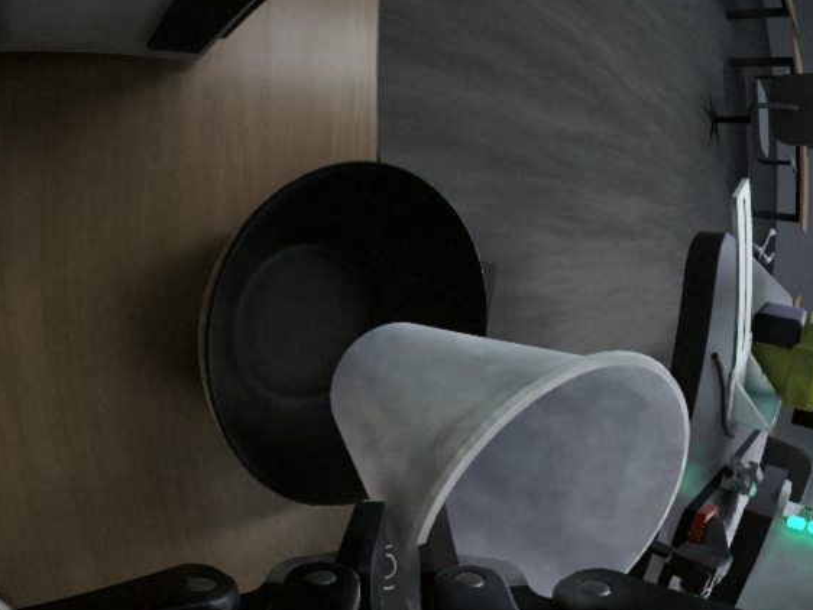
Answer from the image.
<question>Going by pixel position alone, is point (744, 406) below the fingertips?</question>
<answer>no</answer>
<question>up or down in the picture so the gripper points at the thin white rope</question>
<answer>down</answer>
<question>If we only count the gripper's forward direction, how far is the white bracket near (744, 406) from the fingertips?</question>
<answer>17.2 centimeters</answer>
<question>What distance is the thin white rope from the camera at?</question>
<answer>16.9 centimeters</answer>
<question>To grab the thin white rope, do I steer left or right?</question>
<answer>left</answer>
